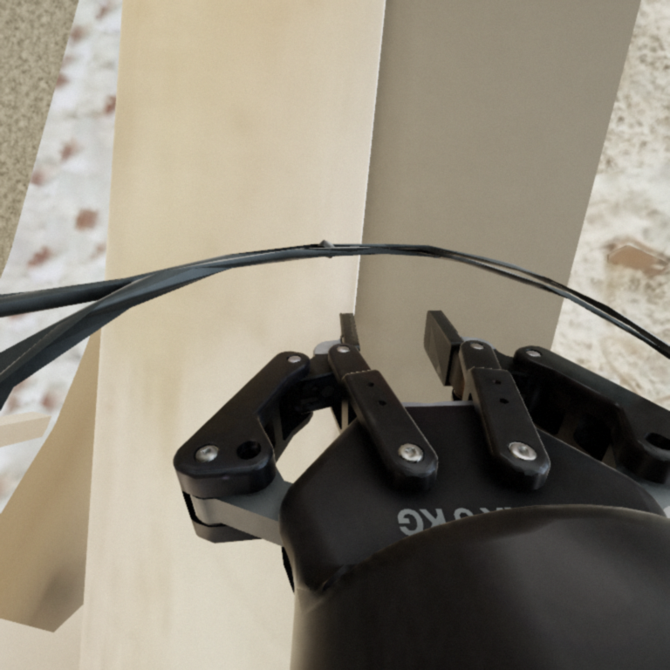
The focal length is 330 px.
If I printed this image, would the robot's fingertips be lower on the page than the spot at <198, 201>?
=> Yes.
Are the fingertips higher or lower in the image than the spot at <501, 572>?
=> In the image, the fingertips appear higher than the spot at <501, 572>.
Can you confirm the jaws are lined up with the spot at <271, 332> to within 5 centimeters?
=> no
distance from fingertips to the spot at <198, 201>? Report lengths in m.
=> The fingertips are 0.138 meters from the spot at <198, 201>.
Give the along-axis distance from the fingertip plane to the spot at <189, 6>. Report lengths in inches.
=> Roughly 4.3 inches ahead of the tips.
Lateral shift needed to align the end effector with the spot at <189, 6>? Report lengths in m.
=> It comes to 0.112 meters left.
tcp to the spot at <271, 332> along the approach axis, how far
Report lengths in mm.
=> That'd be 26 millimeters.
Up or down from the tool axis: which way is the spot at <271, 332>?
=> For pointing at the spot at <271, 332>, the required vertical shift in the gripper's frame is down.
